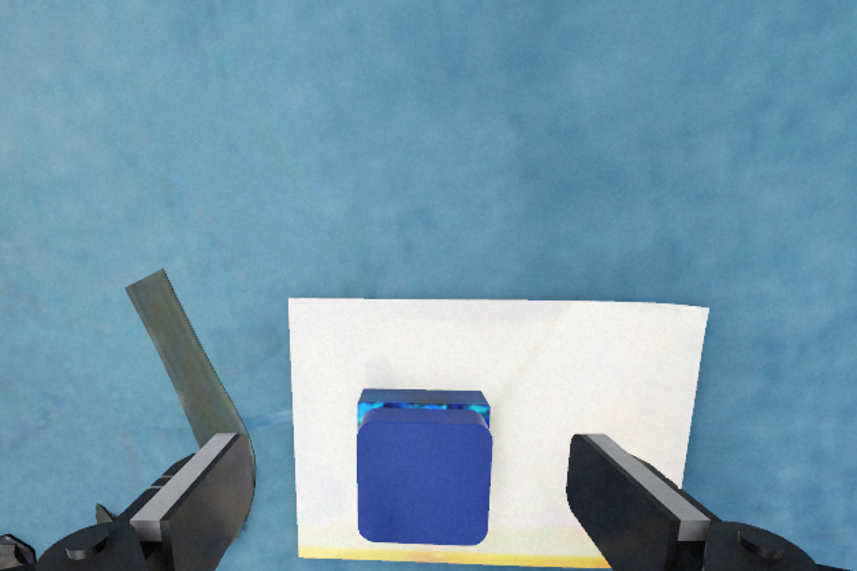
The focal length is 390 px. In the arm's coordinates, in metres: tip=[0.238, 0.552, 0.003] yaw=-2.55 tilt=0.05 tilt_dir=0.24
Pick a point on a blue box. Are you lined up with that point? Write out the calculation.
Blue box: pixel (443, 458)
Going straight down, the gripper lands at: (408, 366)
Gap right in the image ≈ 0.015 m
Gap up in the image ≈ -0.029 m
Image right, in the arm's axes = (cos(yaw), sin(yaw)) = (cos(-2.55), sin(-2.55)) = (-0.830, -0.558)
Image up, in the arm's axes = (-sin(yaw), cos(yaw)) = (0.558, -0.830)
Move = gap right × image right + gap up × image up = 0.015 × (-0.830, -0.558) + (-0.029) × (0.558, -0.830) = (-0.029, 0.016) m
New position = tip + move = (0.238, 0.552) + (-0.029, 0.016) = (0.209, 0.568) m
Distance to move = √((-0.029)² + 0.016²) = 0.033 m
Lined up (within 0.02 m)? 0.033 ≥ 0.02, so no
